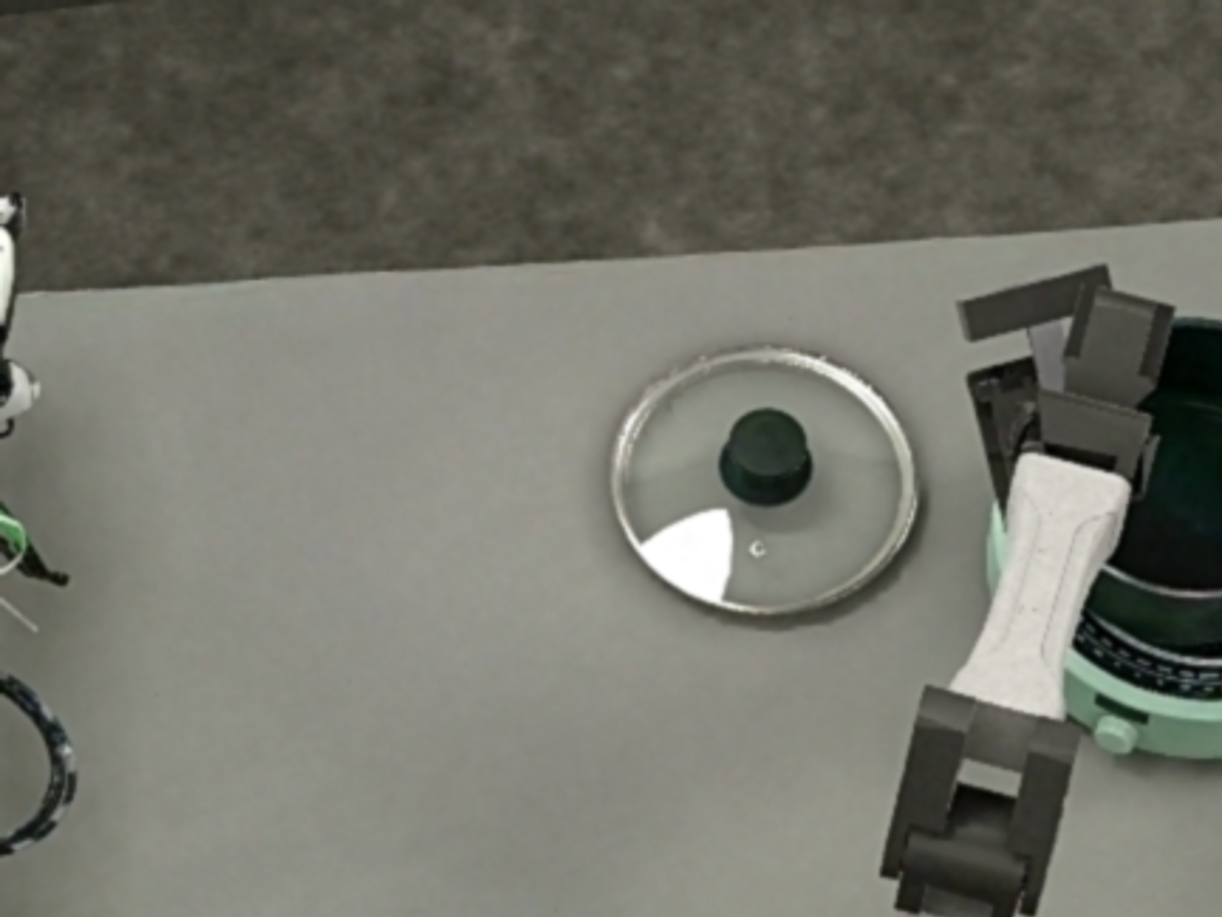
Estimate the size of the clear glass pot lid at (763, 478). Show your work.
Real span ~ 19.8 cm
Opposite edges: (611, 478), (919, 478)
Span in the image = 919 - 611 = 308 px
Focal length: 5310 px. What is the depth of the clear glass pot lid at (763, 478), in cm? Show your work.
Distance from the camera = focal length * real span / span in the image = 5310 * 19.8 / 308 = 341.4 cm
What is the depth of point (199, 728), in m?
3.329
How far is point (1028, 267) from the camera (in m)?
3.527
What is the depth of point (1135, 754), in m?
3.383
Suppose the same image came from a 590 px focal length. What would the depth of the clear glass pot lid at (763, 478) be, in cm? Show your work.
Distance from the camera = focal length * real span / span in the image = 590 * 19.8 / 308 = 37.9 cm
